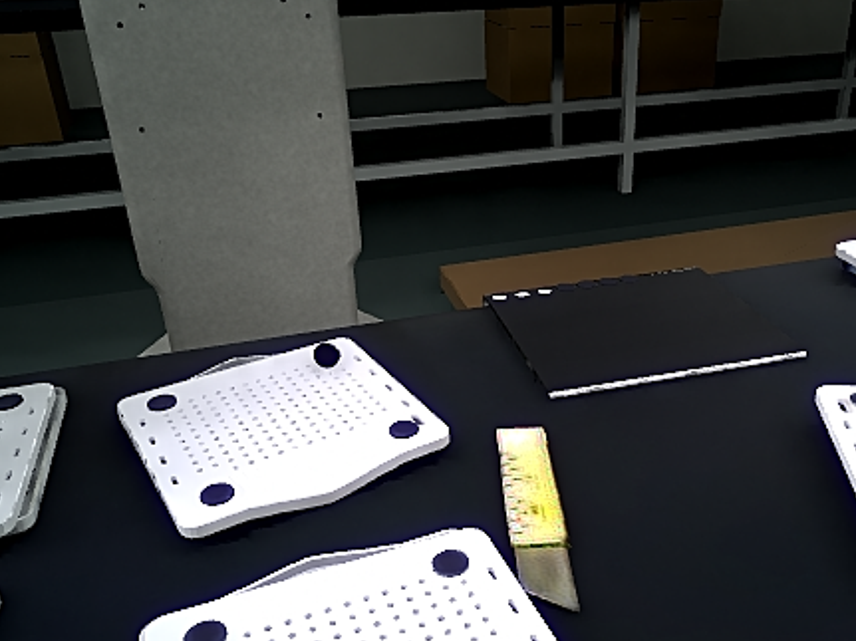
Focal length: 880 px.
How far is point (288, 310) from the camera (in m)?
0.786
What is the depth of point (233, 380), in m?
0.381
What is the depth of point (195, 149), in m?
0.702
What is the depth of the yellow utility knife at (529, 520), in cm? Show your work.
Physical size ≈ 2.0 cm
Opposite edges: (508, 524), (563, 515)
Size in pixels = √((563 - 508)² + (524 - 515)²) = 56 px
Depth = focal length · physical size / size in pixels = 880 · 2.0 / 56 = 31.4 cm
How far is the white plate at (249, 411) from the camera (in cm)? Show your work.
Physical size ≈ 10.4 cm
Opposite edges: (148, 472), (414, 397)
Size in pixels = √((414 - 148)² + (472 - 397)²) = 276 px
Depth = focal length · physical size / size in pixels = 880 · 10.4 / 276 = 33.2 cm
